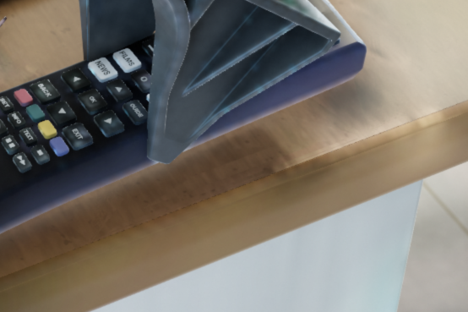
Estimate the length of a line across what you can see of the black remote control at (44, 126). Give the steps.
Physical size ≈ 4.5 cm
Endpoints: (25, 82), (77, 197)
Apparent size = √((77 - 25)² + (197 - 82)²) = 126 px
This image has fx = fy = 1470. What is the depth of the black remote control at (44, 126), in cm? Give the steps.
Depth = focal length × physical size / apparent size = 1470 × 4.5 / 126 = 52.5 cm
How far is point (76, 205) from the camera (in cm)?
54.7
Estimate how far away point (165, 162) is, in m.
0.523
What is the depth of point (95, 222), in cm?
54.2
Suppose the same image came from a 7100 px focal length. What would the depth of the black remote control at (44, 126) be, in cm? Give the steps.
Depth = focal length × physical size / apparent size = 7100 × 4.5 / 126 = 253.6 cm
